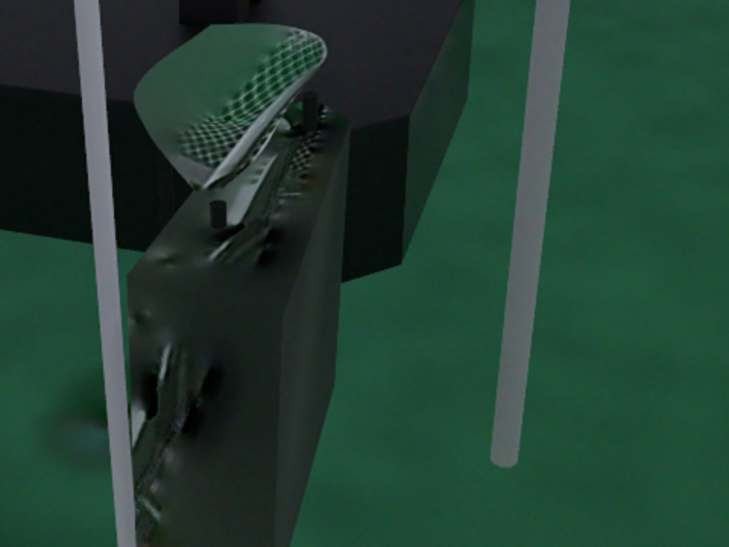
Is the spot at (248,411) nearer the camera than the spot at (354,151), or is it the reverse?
the spot at (248,411)
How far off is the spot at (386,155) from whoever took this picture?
1.75 m
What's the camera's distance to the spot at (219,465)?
1.32 m
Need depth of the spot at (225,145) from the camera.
1.34 m
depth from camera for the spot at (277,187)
1.38 m
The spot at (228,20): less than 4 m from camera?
yes
